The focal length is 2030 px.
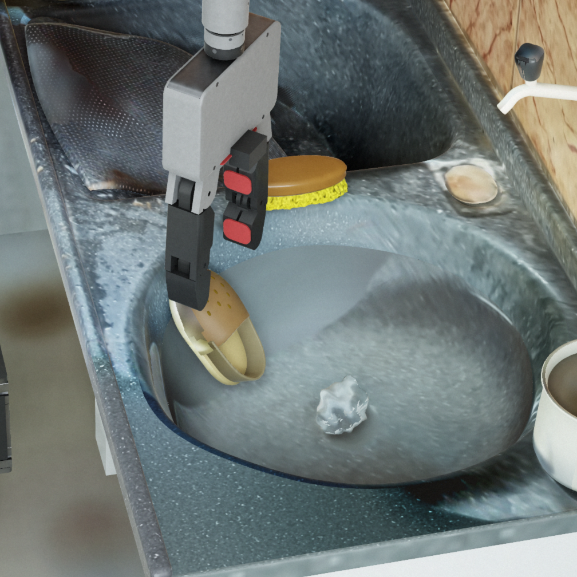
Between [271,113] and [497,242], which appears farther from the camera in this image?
[271,113]

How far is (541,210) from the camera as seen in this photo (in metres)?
2.39

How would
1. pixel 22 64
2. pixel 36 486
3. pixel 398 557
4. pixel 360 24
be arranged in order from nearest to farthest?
pixel 398 557 < pixel 22 64 < pixel 360 24 < pixel 36 486

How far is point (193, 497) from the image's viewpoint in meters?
2.04

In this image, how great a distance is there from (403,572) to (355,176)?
1.895 ft

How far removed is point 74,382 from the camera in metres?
3.45

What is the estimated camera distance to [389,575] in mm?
2079

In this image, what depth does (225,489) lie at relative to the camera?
2.05 metres

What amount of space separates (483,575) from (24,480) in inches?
51.50

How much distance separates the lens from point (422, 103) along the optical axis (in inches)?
104.09

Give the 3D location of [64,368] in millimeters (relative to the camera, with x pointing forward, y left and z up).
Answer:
(3475, 383, -137)

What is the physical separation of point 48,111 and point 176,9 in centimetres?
32.8

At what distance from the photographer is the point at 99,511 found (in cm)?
322.3

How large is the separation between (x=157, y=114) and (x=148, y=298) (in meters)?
0.40

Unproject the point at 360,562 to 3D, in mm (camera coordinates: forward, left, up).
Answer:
(2012, -72, -272)

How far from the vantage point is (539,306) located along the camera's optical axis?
2.32 metres

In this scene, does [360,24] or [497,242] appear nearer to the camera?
[497,242]
